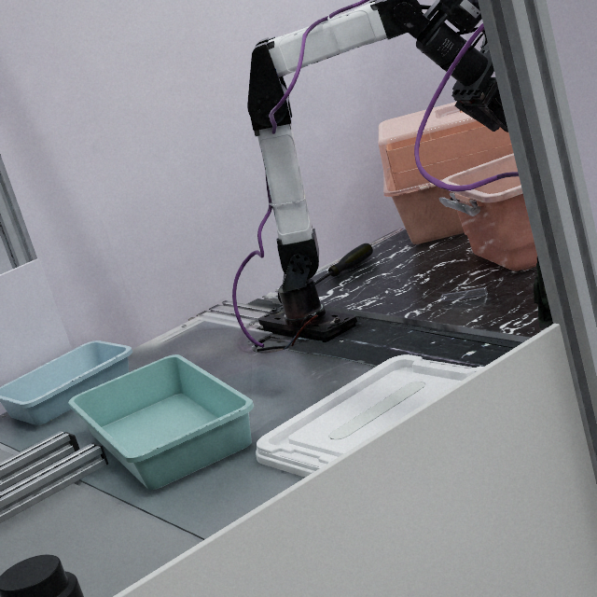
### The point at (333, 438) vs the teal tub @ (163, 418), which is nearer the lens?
point at (333, 438)

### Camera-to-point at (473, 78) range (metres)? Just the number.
1.97

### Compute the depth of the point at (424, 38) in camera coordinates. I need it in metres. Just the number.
1.94

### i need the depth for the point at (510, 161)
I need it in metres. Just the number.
2.22

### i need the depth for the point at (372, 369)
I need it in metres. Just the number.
1.79

